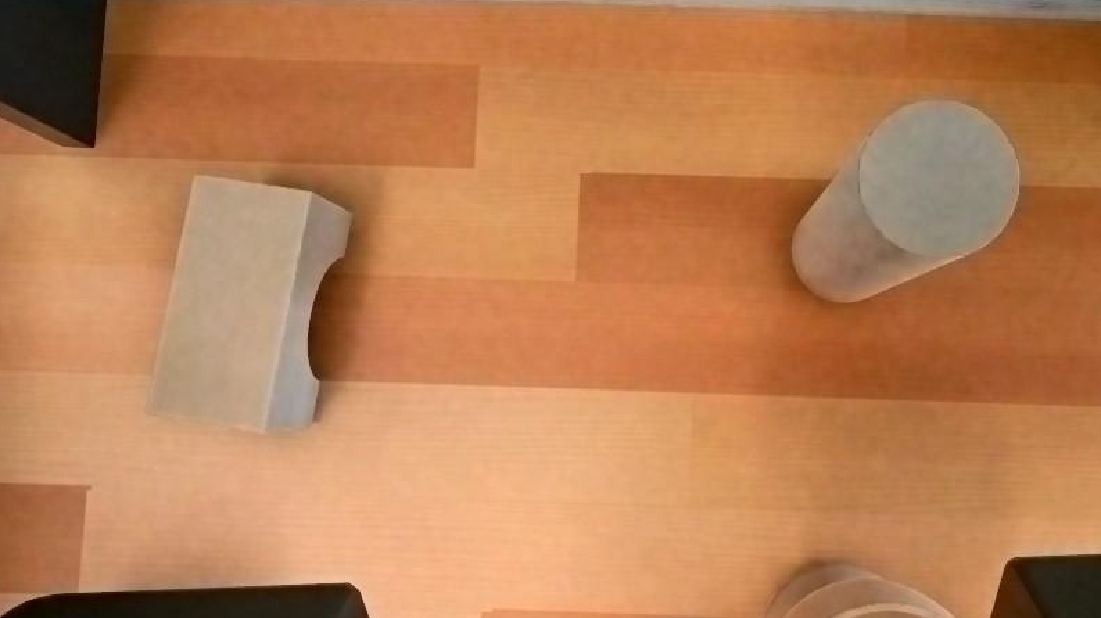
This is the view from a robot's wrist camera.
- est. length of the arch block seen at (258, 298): 6 centimetres
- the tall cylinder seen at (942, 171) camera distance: 16 centimetres
